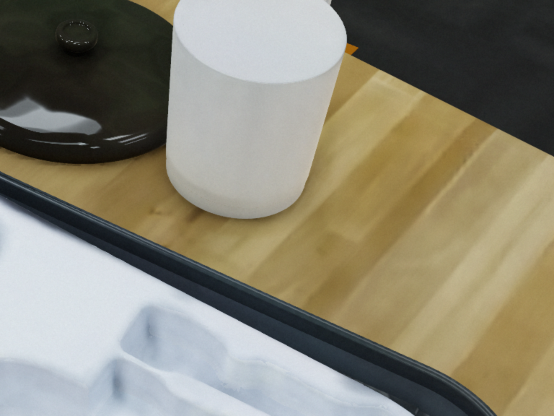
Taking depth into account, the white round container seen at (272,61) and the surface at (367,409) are 10.0 inches apart.
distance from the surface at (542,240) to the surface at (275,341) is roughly 12.1 inches
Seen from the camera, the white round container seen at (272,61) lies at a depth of 26.9 inches.
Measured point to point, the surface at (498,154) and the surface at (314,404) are 13.8 inches apart.
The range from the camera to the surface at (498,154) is 31.1 inches.
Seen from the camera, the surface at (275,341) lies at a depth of 18.4 inches.
